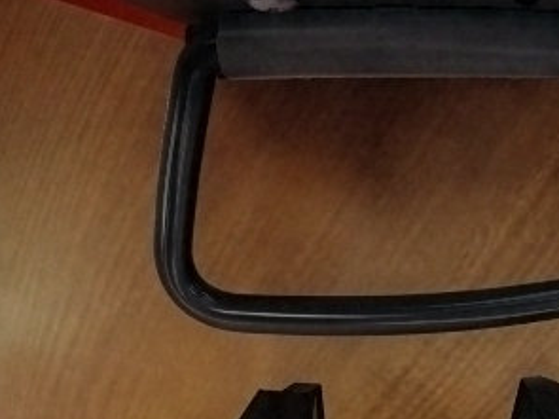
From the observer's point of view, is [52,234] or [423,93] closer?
[423,93]

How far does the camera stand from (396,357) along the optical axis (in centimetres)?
13.3

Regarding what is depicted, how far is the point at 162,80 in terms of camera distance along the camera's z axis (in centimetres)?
12.9

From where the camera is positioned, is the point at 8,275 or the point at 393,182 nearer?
the point at 393,182

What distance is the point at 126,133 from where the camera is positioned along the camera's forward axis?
5.31 inches

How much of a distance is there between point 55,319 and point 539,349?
0.17m

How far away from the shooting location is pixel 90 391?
0.16 metres

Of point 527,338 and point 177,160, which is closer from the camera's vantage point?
point 177,160

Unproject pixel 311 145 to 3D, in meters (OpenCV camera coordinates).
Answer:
(0.009, -0.017, 0.124)

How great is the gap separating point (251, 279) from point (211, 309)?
4.4 centimetres

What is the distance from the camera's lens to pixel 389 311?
0.280ft

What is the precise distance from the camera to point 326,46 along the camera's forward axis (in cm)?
6.8

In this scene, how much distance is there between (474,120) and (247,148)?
0.06 meters

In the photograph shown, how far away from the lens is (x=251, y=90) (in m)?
0.12

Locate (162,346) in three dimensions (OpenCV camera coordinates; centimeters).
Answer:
(-4.0, 4.6, 14.9)

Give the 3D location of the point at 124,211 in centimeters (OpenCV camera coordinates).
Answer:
(-4.9, 0.2, 14.1)

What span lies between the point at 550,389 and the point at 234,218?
0.303ft

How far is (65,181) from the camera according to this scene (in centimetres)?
14.4

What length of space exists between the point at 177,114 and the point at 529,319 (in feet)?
0.25

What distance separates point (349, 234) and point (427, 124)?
0.121 feet

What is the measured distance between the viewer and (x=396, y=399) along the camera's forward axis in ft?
0.45

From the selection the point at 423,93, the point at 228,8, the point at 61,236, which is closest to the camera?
the point at 228,8

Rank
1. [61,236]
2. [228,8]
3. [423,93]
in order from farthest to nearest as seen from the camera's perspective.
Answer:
[61,236] → [423,93] → [228,8]
